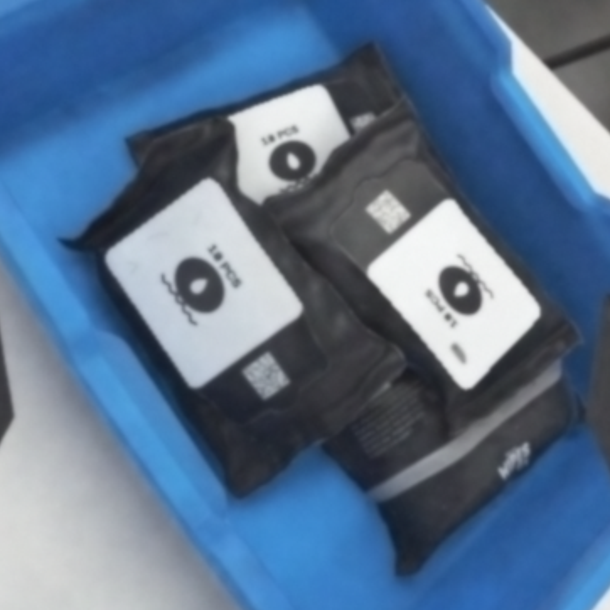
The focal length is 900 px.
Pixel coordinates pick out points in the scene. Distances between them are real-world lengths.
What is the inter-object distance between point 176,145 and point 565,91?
265 millimetres

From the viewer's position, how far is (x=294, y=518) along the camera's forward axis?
0.394 metres

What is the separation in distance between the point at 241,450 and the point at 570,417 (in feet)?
0.519

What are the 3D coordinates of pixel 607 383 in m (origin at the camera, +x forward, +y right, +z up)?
(0.153, 0.051, -0.013)

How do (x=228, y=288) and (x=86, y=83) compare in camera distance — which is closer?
(x=228, y=288)

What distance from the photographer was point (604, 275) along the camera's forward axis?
42.1cm

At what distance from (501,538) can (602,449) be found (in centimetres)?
27.5

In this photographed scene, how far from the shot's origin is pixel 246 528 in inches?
15.14

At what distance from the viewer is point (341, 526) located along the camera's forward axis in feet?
1.317

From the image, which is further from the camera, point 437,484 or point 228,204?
point 437,484

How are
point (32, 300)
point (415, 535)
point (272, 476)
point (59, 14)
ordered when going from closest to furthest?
point (32, 300) → point (59, 14) → point (272, 476) → point (415, 535)

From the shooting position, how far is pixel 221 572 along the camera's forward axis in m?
0.304

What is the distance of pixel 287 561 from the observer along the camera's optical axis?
0.389 meters

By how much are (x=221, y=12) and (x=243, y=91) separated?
0.038 meters

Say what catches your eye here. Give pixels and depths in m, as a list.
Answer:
- black pouch [236,282]: 0.352 m

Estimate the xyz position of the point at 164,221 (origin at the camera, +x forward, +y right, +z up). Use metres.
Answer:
(0.354, -0.055, 0.033)

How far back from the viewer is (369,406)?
391 millimetres

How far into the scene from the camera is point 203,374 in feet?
1.181
